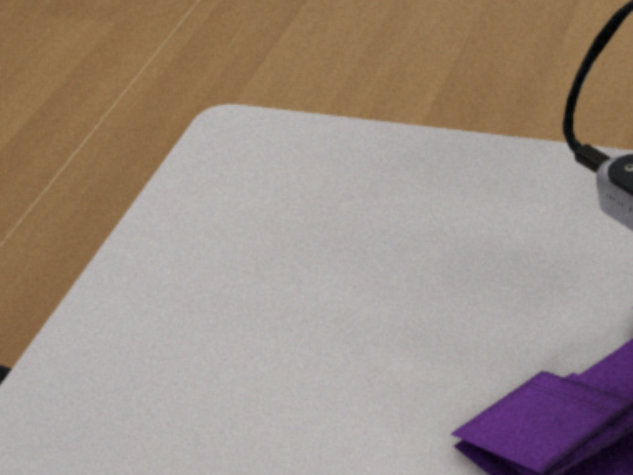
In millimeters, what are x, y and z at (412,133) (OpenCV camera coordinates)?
(77, -83, 1067)

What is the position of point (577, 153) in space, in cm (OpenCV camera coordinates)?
(13.9, -4.5, 71.0)

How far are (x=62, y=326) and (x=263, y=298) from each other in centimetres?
14.1

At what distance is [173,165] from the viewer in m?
1.071

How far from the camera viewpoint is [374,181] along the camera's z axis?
3.358ft

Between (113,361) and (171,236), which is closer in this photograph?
(113,361)

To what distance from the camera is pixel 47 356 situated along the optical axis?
0.915 meters

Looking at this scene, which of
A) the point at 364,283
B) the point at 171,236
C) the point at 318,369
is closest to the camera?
the point at 318,369

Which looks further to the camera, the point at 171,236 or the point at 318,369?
the point at 171,236

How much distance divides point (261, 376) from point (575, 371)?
0.666 feet

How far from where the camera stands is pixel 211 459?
0.825m

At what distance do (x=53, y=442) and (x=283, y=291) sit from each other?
0.623 ft

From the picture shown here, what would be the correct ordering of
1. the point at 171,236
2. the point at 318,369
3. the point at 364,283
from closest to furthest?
the point at 318,369
the point at 364,283
the point at 171,236

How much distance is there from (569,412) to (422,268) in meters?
0.192

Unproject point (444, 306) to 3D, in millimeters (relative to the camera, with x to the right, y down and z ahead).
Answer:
(87, 47, 907)

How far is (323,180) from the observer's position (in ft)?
3.388

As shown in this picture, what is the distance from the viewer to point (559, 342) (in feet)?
2.843

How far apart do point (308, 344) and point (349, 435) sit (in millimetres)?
88

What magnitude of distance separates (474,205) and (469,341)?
14.4cm

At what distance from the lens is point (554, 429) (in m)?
0.770

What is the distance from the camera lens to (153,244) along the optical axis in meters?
0.995

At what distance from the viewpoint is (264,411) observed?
851 millimetres
